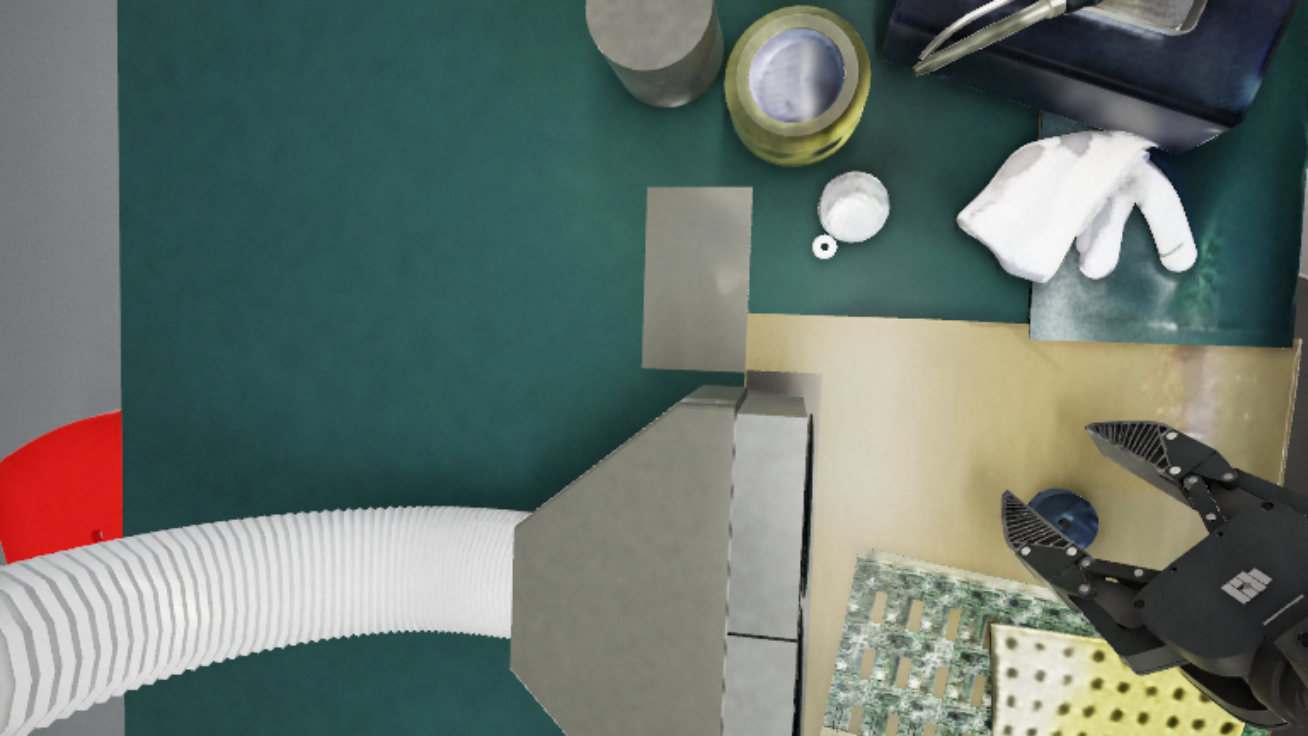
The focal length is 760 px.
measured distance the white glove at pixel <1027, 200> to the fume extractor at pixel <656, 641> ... 0.355 m.
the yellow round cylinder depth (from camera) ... 0.466 m.
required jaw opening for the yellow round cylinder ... 0.090 m.
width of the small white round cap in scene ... 0.047 m.
